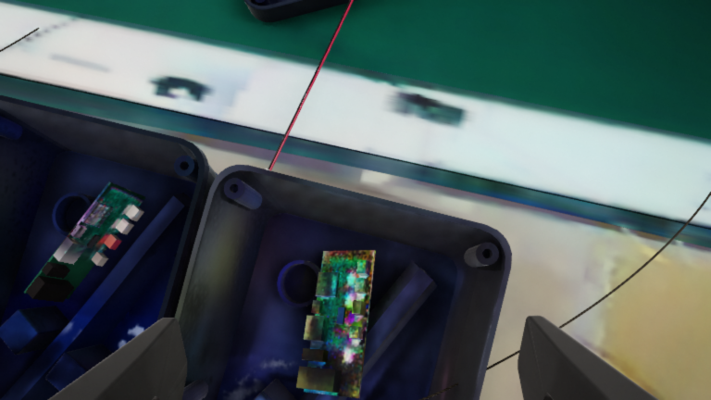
end effector lateral offset to the green circuit board at (69, 256) (centimetres; count right as positive)	-16.1
distance, fingertips to the circuit board at (349, 293) (centimetres)	19.3
the spot at pixel (706, 316) lateral offset from jaws (centimetres; count right as positive)	20.1
fingertip advance needed to reach the green circuit board at (69, 256) (centimetres)	17.2
the spot at pixel (394, 81) lateral offset from jaws (centimetres; count right as positive)	2.6
